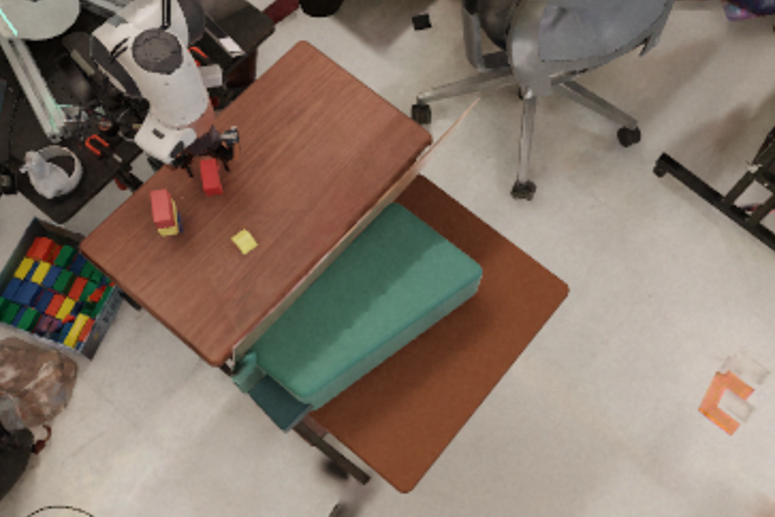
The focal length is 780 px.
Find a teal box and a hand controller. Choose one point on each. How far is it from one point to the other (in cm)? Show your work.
Teal box: at (323, 362), depth ~ 133.3 cm
Hand controller: at (39, 176), depth ~ 141.2 cm
Gap across the image ~ 61.8 cm
Depth gap = 141.2 - 133.3 = 7.9 cm
Straight-line distance = sqrt(gap across the image**2 + depth gap**2) = sqrt(61.8**2 + 7.9**2) = 62.3 cm
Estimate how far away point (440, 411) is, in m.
1.475
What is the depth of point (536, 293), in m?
1.566
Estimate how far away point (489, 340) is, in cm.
152.7
